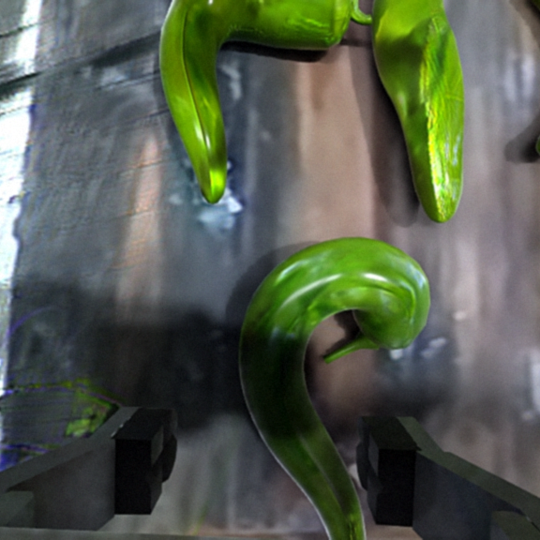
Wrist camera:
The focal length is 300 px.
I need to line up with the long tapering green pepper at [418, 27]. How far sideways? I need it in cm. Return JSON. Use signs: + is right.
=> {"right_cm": 7.4}
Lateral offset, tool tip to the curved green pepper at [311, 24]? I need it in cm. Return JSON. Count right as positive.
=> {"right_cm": 2.1}
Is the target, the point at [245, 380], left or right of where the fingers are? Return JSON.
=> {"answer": "left"}
